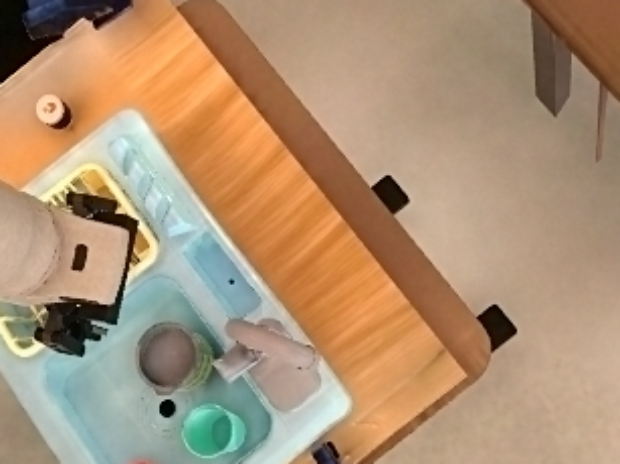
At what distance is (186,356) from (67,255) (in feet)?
0.835

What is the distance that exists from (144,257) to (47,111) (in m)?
0.224

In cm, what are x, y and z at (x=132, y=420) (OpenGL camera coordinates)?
(-18.3, -19.3, -120.8)

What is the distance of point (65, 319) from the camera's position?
3.535ft

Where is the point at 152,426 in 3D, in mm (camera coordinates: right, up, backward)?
(-161, -199, -1203)

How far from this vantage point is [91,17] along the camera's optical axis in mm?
1308

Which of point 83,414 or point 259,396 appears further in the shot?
point 83,414

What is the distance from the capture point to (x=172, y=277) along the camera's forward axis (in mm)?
1173

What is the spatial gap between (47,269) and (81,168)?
29.6 cm

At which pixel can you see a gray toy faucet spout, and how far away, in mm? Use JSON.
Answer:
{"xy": [289, 352], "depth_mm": 970}

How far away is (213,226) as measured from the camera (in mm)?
1173

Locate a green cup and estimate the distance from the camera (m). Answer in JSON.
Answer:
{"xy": [225, 430], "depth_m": 1.183}

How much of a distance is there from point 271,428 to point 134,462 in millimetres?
168

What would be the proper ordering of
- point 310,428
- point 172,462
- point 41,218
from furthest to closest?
point 172,462, point 310,428, point 41,218

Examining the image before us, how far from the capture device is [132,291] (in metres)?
1.182

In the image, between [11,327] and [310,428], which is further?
[11,327]

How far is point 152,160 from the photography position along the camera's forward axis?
1.200 meters

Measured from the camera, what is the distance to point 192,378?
1.159 metres

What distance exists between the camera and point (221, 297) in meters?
1.182
